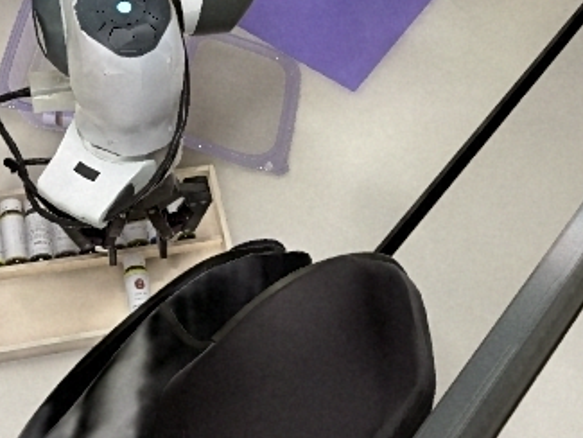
From where the picture was taken, point x=36, y=252 is about 123 centimeters away.
From where the picture was taken, point x=413, y=29 is about 147 centimeters away.
From where the picture was taken, point x=408, y=35 is about 146 centimeters away.
From where the picture was taken, point x=104, y=293 is about 124 centimeters away.
From where the picture was taken, point x=447, y=192 is about 134 centimeters away.
From where the picture was taken, point x=327, y=88 is about 141 centimeters away.
The scene depth at point x=341, y=56 is 143 centimeters.
